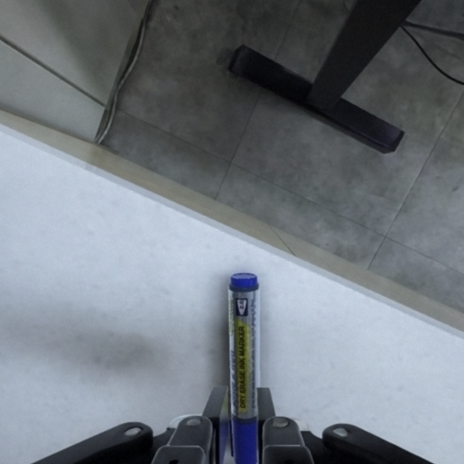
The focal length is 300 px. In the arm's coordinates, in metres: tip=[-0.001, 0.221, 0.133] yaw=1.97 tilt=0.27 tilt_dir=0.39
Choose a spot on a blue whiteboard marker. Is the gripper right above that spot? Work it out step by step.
Blue whiteboard marker: pixel (247, 293)
Where the gripper would land: (242, 365)
Offset right in the picture ~ 0.004 m
Offset up in the picture ~ 0.045 m
Picture right, in the arm's axes = (cos(yaw), sin(yaw)) = (cos(1.97), sin(1.97)) = (-0.389, 0.921)
Picture up, in the arm's axes = (-sin(yaw), cos(yaw)) = (-0.921, -0.389)
Move = offset right * picture right + offset up * picture up = 0.004 * (-0.389, 0.921) + 0.045 * (-0.921, -0.389) = (-0.043, -0.014) m
Target = tip + move = (-0.001, 0.221) + (-0.043, -0.014) = (-0.044, 0.207) m
Length of the move = sqrt((-0.043)**2 + (-0.014)**2) = 0.045 m
Lined up (within 0.02 m)? 0.045 >= 0.02, so no
